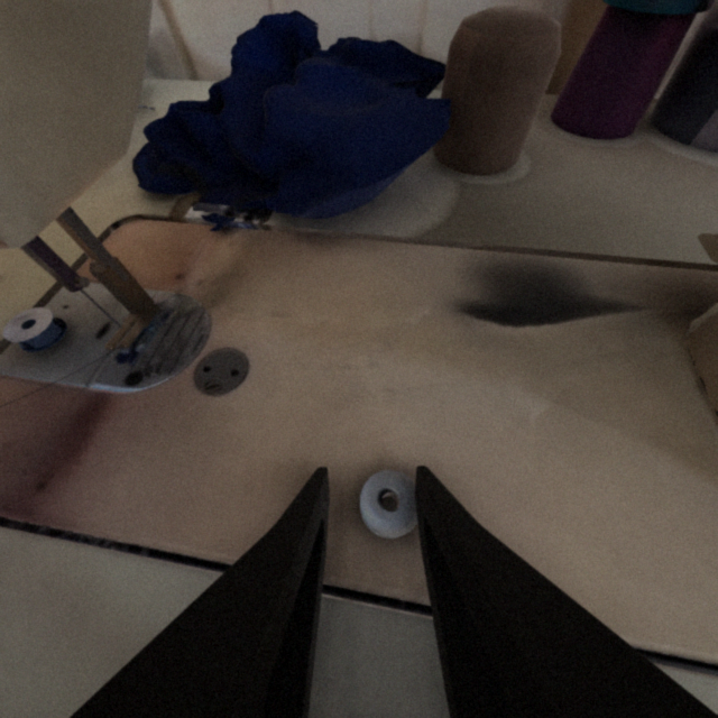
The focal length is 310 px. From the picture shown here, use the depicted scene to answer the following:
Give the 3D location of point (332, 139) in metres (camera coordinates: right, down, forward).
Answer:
(-0.015, -0.122, 0.174)

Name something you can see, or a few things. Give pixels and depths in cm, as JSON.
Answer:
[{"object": "blue thread bobbin", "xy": [44, 325], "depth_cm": 14.8}, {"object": "beige-brown thread spool", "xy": [505, 104], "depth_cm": 18.9}, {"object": "bluish-white bobbin", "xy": [381, 518], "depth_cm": 10.3}]

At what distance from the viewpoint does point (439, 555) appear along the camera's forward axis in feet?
0.28

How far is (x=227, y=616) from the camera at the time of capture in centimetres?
4.7

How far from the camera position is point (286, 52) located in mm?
235

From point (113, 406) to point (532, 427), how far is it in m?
0.18

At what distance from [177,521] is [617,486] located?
163 mm

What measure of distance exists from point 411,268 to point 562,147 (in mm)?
189

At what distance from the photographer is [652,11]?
196 mm

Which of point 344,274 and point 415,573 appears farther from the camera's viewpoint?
point 344,274

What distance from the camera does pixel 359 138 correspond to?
17.3 centimetres

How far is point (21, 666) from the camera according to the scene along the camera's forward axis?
92 mm

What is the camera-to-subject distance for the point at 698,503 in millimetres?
113

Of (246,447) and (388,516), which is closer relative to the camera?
(388,516)

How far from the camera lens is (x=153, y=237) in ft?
0.66

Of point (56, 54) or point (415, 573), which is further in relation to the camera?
point (415, 573)

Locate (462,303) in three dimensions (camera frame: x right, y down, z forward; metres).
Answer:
(0.055, -0.030, 0.166)
